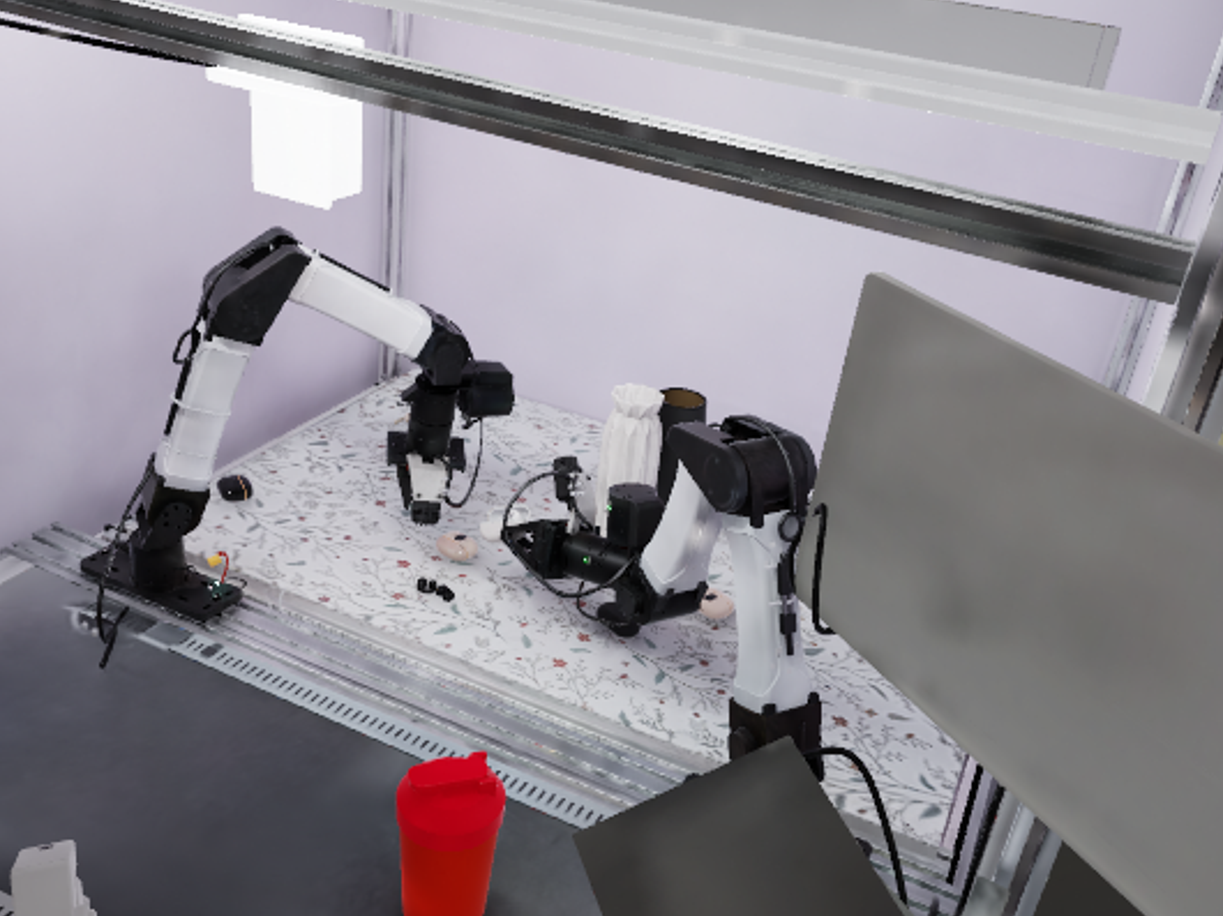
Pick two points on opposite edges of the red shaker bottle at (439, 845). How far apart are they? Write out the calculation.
Physical size ~ 8.2 cm
Endpoints: (399, 845), (495, 845)
Size in the image = 495 - 399 = 96 px
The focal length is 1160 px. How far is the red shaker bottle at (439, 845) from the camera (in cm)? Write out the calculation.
Distance = focal length * physical size / size in the image = 1160 * 8.2 / 96 = 99.1 cm
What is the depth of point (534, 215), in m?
1.933
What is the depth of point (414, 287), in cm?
208.6
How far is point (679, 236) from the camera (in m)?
1.842
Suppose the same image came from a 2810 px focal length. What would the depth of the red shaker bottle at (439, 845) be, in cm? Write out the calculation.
Distance = focal length * physical size / size in the image = 2810 * 8.2 / 96 = 240.0 cm
